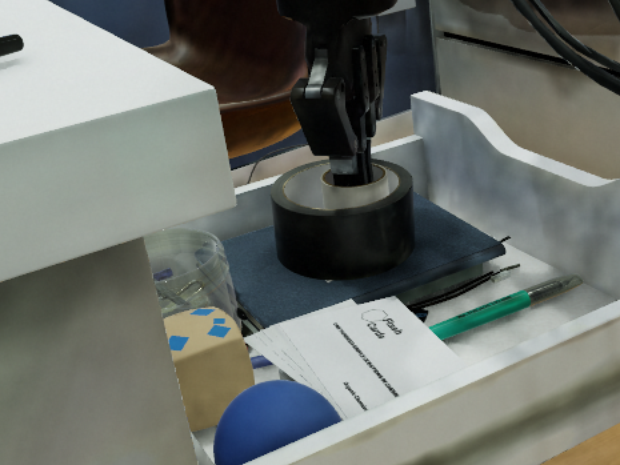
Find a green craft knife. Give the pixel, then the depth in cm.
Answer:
[550,288], 61.1 cm

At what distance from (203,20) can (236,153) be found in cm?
36.7

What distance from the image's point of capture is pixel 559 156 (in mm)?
1987

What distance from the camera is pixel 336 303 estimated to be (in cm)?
60.1

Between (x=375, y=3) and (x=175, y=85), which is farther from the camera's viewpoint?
(x=375, y=3)

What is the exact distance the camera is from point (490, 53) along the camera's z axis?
209.3 cm

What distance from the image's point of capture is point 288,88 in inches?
49.29

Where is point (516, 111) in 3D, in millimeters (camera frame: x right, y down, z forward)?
(452, -266, 2069)

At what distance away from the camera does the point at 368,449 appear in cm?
42.5

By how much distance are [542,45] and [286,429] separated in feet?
5.402

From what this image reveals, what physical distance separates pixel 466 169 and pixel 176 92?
49.7 centimetres

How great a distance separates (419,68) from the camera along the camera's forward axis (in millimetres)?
2269

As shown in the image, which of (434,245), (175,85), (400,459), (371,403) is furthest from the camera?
(434,245)

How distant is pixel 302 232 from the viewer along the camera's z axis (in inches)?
24.35

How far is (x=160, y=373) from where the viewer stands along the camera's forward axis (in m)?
0.341

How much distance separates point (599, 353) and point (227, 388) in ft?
0.662

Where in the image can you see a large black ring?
(358,239)

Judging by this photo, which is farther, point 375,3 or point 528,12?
point 375,3

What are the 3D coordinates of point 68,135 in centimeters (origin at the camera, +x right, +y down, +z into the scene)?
(-5.8, -2.4, 23.5)
